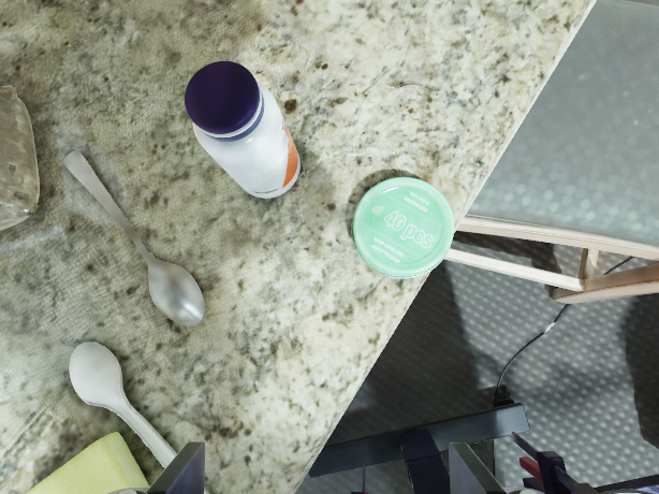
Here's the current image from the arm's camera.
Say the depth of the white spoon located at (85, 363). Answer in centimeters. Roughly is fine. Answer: roughly 29 cm
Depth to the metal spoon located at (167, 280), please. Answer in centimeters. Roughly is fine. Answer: roughly 30 cm
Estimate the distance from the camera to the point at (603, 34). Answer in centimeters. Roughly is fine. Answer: roughly 65 cm
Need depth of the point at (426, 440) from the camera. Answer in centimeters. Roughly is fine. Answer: roughly 99 cm
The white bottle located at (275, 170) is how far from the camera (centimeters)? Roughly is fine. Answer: roughly 27 cm
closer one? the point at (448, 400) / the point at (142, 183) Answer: the point at (142, 183)
